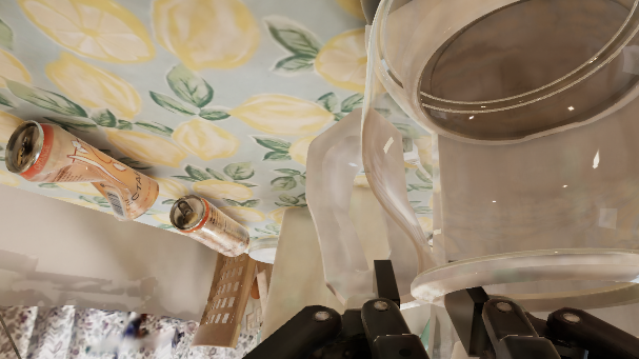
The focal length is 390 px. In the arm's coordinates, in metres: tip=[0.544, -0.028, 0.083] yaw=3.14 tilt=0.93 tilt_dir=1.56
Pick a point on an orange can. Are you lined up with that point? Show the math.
Orange can: at (39, 160)
Going straight down, the gripper lands at: (417, 265)
Gap right in the image ≈ -0.327 m
Gap up in the image ≈ -0.172 m, after correcting for the viewing angle (in raw pixels, the point is above the landing spot)
Image right, in the arm's axes = (cos(yaw), sin(yaw)) = (cos(3.14), sin(3.14)) = (-1.000, 0.002)
Image up, in the arm's axes = (-sin(yaw), cos(yaw)) = (-0.002, -1.000)
Move = gap right · image right + gap up · image up = -0.327 · (-1.000, 0.002) + (-0.172) · (-0.002, -1.000) = (0.327, 0.171) m
New position = tip + move = (0.544, -0.028) + (0.327, 0.171) = (0.871, 0.143) m
Length of the move = √(0.327² + 0.171²) = 0.369 m
Lined up (within 0.02 m)? 0.369 ≥ 0.02, so no
